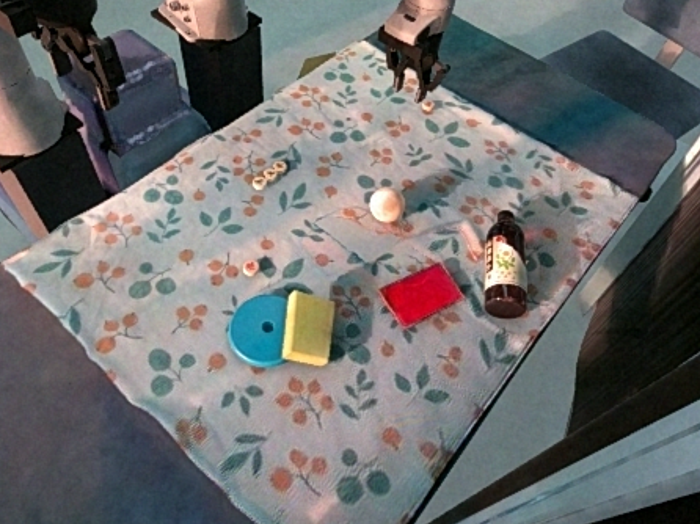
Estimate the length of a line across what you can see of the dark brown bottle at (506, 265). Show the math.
Actual size ~ 17.8 cm
Edge pixels: (504, 318), (508, 216)
Size in the image = sqrt((508 - 504)**2 + (318 - 216)**2) = 102 px
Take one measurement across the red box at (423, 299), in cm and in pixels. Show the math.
Actual size ~ 7.9 cm
Edge pixels: (410, 274), (432, 316)
Size in the image = sqrt((432 - 410)**2 + (316 - 274)**2) = 47 px
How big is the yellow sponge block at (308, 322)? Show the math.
Actual size ~ 10.1 cm
Edge pixels: (303, 363), (312, 295)
Size in the image = sqrt((312 - 303)**2 + (363 - 295)**2) = 69 px
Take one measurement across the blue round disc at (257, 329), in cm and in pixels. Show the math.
Actual size ~ 11.3 cm
Edge pixels: (257, 295), (259, 366)
Size in the image = sqrt((259 - 257)**2 + (366 - 295)**2) = 71 px
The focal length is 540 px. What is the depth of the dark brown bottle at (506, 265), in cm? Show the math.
Distance from the camera = focal length * actual size / size in the image = 540 * 17.8 / 102 = 94.2 cm
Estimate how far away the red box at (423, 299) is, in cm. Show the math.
Distance from the camera = focal length * actual size / size in the image = 540 * 7.9 / 47 = 90.8 cm
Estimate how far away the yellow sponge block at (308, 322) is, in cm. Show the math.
Distance from the camera = focal length * actual size / size in the image = 540 * 10.1 / 69 = 79.0 cm
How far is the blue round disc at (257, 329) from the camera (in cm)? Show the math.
Distance from the camera = focal length * actual size / size in the image = 540 * 11.3 / 71 = 85.9 cm
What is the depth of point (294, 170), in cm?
103.6
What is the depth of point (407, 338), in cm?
83.9
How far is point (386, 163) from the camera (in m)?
1.07
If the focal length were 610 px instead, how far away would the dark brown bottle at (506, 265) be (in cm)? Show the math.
Distance from the camera = focal length * actual size / size in the image = 610 * 17.8 / 102 = 106.5 cm
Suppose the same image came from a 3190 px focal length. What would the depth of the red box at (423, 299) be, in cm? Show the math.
Distance from the camera = focal length * actual size / size in the image = 3190 * 7.9 / 47 = 536.2 cm
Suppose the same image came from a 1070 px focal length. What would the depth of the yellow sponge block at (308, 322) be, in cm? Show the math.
Distance from the camera = focal length * actual size / size in the image = 1070 * 10.1 / 69 = 156.6 cm
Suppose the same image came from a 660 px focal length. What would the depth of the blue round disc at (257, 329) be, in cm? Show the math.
Distance from the camera = focal length * actual size / size in the image = 660 * 11.3 / 71 = 105.0 cm
